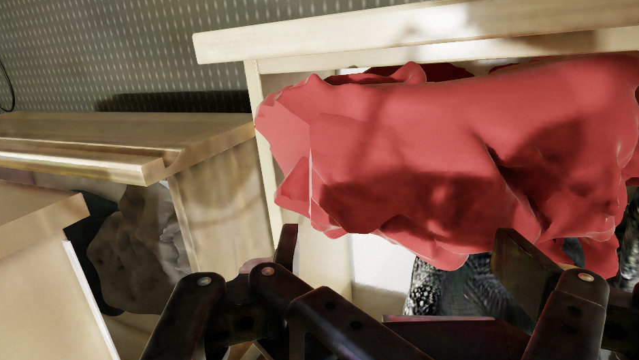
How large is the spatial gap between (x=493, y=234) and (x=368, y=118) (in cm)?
8.3

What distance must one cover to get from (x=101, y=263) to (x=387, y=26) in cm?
67.9

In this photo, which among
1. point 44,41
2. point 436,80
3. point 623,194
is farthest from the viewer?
point 44,41

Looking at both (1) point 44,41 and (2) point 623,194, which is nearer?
(2) point 623,194

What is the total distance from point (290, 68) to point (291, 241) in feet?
0.490

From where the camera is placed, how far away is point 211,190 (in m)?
0.380

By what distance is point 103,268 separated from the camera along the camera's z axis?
64.2 cm

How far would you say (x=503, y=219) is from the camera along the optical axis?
0.557ft

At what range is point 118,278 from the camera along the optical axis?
2.059 ft

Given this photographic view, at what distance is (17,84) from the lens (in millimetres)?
1185

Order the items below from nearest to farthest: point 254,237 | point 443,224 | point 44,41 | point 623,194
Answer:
1. point 443,224
2. point 623,194
3. point 254,237
4. point 44,41

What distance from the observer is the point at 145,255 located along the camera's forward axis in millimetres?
515

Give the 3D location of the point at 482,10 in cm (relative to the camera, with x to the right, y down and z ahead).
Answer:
(7.1, -7.4, 15.4)

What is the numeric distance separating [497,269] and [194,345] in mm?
128

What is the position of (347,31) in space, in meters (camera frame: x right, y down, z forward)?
(0.014, -0.076, 0.181)

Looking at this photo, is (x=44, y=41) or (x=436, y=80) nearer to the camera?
(x=436, y=80)

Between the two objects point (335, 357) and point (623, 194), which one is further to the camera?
point (623, 194)

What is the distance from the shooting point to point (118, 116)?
0.543 meters

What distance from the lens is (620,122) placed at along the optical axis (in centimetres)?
17.4

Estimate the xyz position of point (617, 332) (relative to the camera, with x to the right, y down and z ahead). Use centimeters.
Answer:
(9.0, 4.6, 10.5)

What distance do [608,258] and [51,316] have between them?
1.189 feet

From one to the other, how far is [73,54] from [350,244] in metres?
1.027

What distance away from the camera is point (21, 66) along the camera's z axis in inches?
44.75
